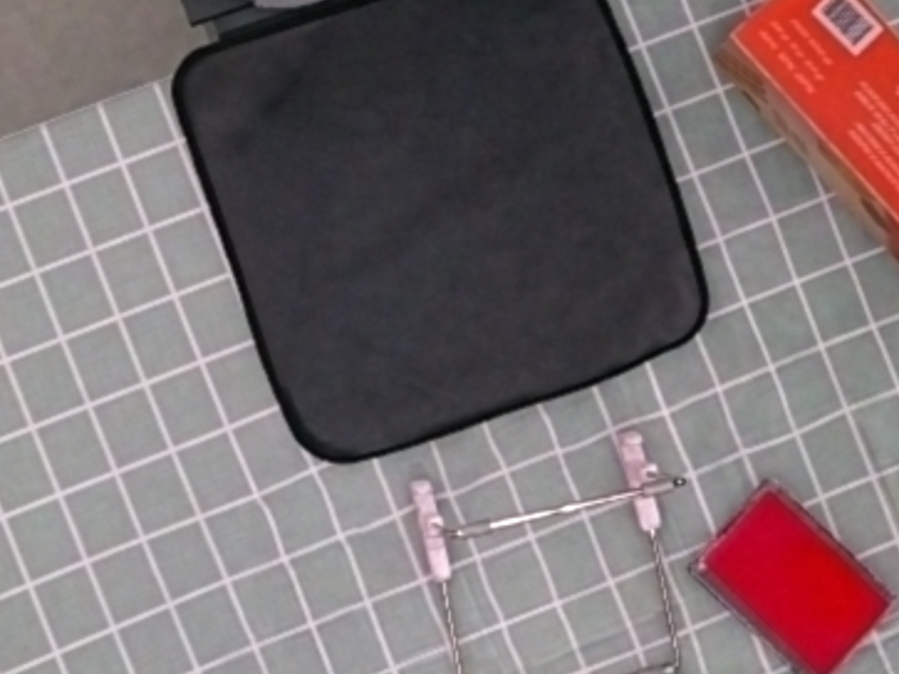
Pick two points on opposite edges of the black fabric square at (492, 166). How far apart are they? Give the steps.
Real size ≈ 30.4 cm
Opposite edges: (225, 259), (653, 111)
Size in pixels = √((653 - 225)² + (259 - 111)²) = 453 px
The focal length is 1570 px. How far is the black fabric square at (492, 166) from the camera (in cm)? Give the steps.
Depth = focal length · real size / size in pixels = 1570 · 30.4 / 453 = 105.4 cm
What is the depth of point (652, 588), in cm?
105.7
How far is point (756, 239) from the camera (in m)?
1.074
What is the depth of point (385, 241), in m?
1.050
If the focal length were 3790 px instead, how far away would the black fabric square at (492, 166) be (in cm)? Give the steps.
Depth = focal length · real size / size in pixels = 3790 · 30.4 / 453 = 254.3 cm
